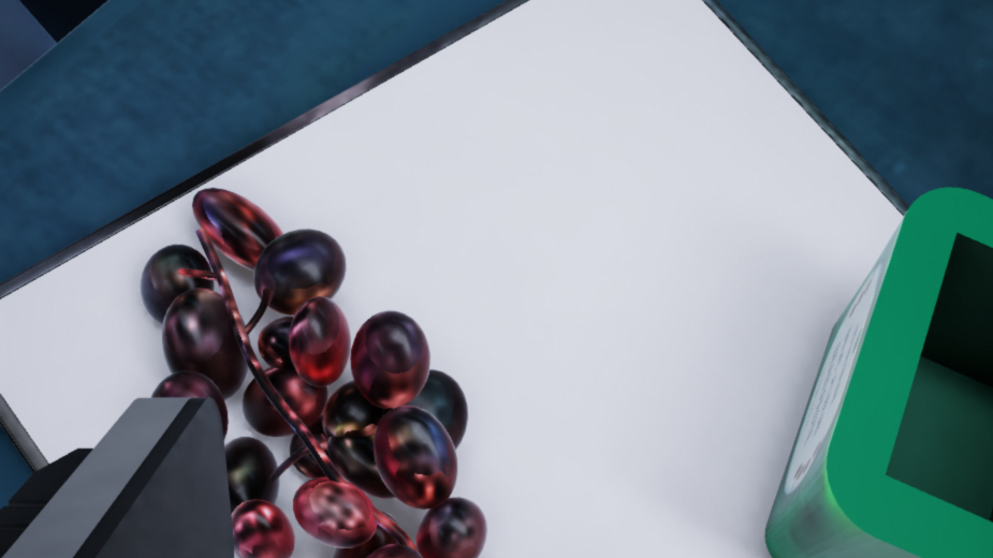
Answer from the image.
in my own camera frame should I move up or down so I'm pointing straight at the spot at pixel <456, 500>
=> Down
Looking at the gripper, is the spot at pixel <456, 500> off to its left or its right?
=> Left
Are you pointing at the dark red grapes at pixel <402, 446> closely enough that the miss is under 40 mm?
=> No
In this wrist-cam shot, is the spot at pixel <228, 184> on the left or the right side of the fingers?
=> Left
How far away from the viewer does the dark red grapes sit (millimetres)?
=> 243 mm
